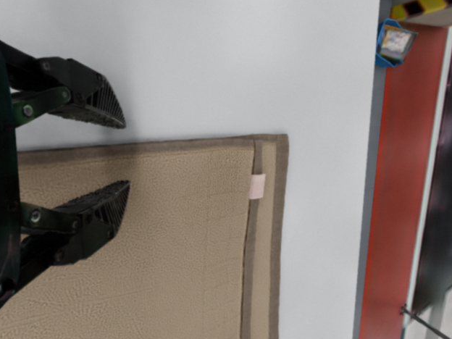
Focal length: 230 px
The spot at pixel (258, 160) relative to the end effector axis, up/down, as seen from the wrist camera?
Target offset 1.0 cm down.
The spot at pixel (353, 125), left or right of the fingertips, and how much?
27.6 cm right.
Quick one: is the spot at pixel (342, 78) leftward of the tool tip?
nope
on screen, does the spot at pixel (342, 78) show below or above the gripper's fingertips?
In the image, the spot at pixel (342, 78) is above the gripper's fingertips.
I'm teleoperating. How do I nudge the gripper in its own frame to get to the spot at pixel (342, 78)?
Shift 24.6 cm right, 9.8 cm up and 14.0 cm forward.
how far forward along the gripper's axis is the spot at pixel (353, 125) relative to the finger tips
That'd be 17.0 cm.
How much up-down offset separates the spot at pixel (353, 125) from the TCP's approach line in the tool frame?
A correction of 3.6 cm up.
